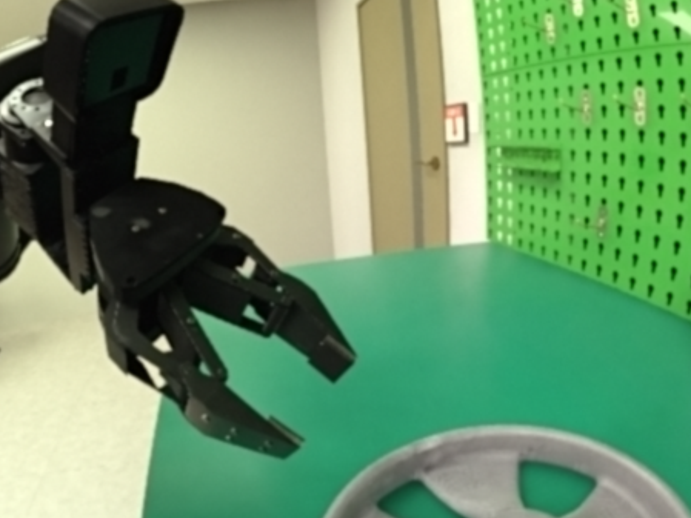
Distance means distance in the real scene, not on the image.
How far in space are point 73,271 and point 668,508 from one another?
17.69 inches

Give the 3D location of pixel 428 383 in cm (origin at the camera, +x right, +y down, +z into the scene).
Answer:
(10.4, 15.4, 51.3)

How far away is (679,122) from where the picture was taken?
22.92 inches

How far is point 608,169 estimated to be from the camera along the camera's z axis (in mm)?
777

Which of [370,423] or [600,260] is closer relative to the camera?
[370,423]

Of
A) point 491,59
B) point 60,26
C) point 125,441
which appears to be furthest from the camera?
point 125,441

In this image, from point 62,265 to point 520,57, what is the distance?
1.110 metres

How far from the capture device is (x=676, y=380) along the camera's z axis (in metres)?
0.442

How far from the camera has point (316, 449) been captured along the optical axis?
40.3cm

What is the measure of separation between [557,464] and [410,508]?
0.486ft

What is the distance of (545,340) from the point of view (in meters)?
0.600

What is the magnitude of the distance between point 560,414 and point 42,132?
1.694 feet

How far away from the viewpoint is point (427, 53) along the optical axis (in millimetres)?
1846

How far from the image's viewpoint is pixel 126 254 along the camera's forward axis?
170 mm

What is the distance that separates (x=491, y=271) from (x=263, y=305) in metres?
0.831

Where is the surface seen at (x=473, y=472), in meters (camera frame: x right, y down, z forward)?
(0.115, 0.189, 0.338)

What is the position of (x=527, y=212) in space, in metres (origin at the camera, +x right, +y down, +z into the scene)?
(0.481, -0.133, 1.077)

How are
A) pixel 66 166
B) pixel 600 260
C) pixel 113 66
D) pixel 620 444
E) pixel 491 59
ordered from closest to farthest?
pixel 113 66 < pixel 66 166 < pixel 620 444 < pixel 600 260 < pixel 491 59

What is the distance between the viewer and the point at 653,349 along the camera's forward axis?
0.531m

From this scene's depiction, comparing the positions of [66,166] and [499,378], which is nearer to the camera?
[66,166]

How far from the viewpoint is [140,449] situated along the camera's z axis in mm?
1641

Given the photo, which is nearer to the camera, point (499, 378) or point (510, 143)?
point (499, 378)

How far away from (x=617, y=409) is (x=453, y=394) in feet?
0.669
